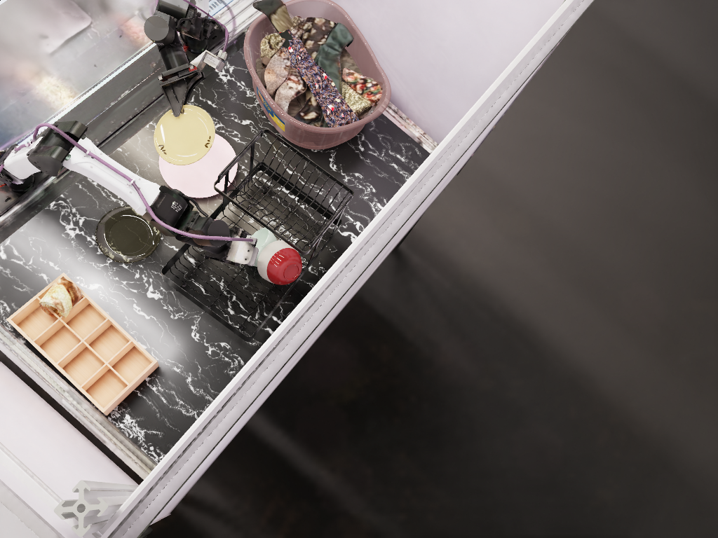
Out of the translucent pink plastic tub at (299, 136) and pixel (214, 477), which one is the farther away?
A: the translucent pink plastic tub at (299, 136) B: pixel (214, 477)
B
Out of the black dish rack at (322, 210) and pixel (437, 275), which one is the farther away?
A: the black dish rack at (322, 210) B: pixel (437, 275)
B
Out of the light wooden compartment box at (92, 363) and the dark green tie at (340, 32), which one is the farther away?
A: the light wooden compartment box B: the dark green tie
B
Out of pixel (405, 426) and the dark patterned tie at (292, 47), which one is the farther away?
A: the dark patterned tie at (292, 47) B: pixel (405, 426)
B
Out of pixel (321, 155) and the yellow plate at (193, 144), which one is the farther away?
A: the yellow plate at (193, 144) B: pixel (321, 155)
B
